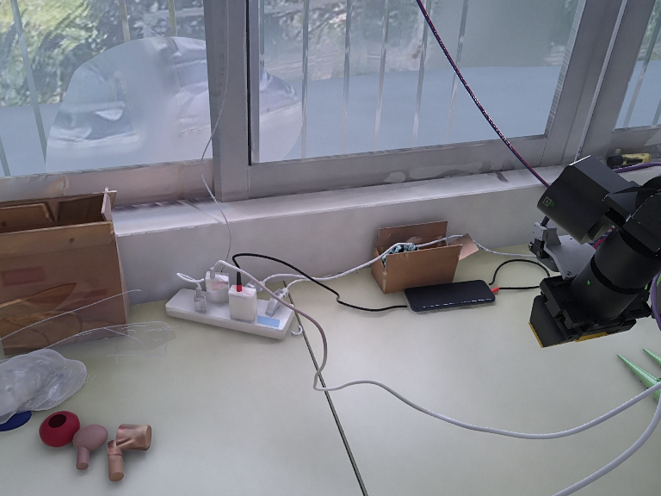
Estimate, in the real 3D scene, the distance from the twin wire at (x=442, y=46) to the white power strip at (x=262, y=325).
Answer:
approx. 53.0cm
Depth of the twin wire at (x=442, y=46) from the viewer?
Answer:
approx. 91.0cm
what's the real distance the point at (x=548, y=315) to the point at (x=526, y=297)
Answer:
approx. 39.8cm
